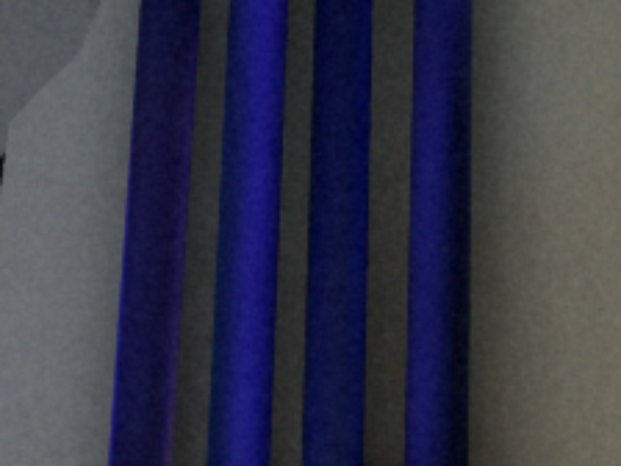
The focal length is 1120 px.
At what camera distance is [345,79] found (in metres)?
0.158

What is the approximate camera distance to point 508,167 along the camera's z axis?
15.9 cm

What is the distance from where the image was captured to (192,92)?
165mm

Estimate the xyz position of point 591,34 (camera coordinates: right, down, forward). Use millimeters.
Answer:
(41, -29, 161)

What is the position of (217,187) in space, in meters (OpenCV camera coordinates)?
(-0.013, -0.006, 0.165)

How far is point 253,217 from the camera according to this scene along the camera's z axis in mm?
155

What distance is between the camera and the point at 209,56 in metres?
0.170

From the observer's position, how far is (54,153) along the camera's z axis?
0.560 feet

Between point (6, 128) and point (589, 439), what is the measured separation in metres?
0.095

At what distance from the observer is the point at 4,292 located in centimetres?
16.7

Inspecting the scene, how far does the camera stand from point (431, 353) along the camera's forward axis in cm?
14.0

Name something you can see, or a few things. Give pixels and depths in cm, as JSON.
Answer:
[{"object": "blue stick", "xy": [142, 409], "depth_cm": 15.2}]

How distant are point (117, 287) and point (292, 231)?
1.01 inches
